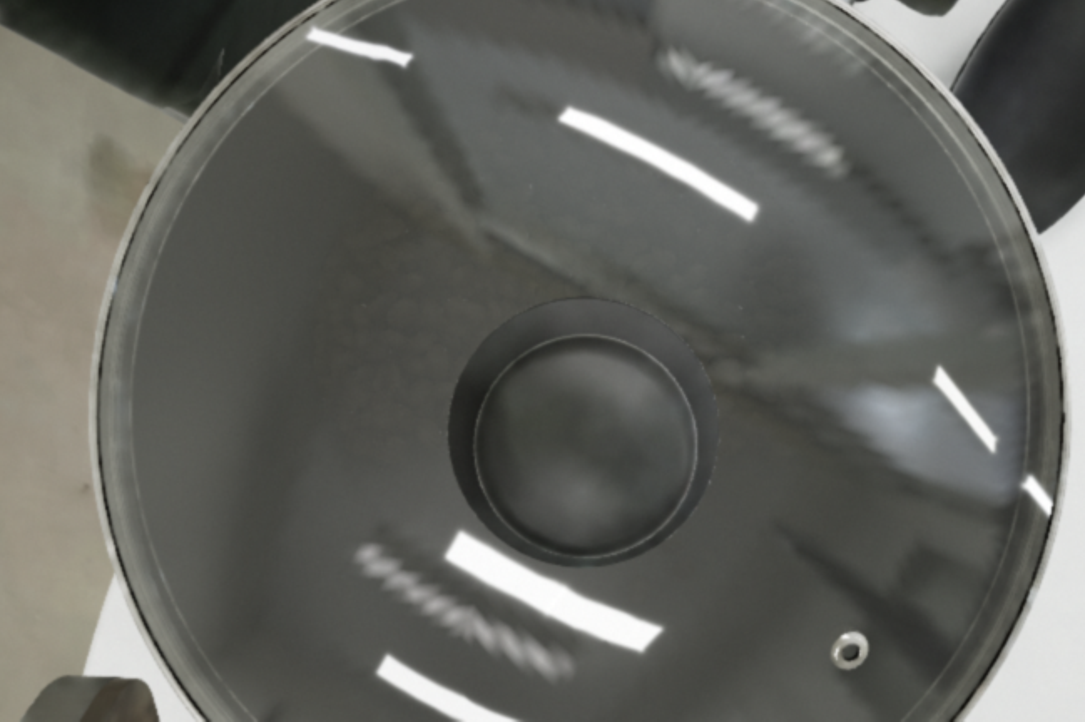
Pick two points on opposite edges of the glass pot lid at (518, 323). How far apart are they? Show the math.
Physical span: about 24.1 cm
Opposite edges: (96, 323), (1062, 323)
Span in pixels = 1062 - 96 = 966 px
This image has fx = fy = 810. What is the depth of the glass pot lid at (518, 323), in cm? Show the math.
Distance from the camera = focal length * physical span / span in pixels = 810 * 24.1 / 966 = 20.2 cm
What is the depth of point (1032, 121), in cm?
31.1
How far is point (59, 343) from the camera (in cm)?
104.4
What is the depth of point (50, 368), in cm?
104.4
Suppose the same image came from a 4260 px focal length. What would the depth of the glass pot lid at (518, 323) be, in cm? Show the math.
Distance from the camera = focal length * physical span / span in pixels = 4260 * 24.1 / 966 = 106.3 cm
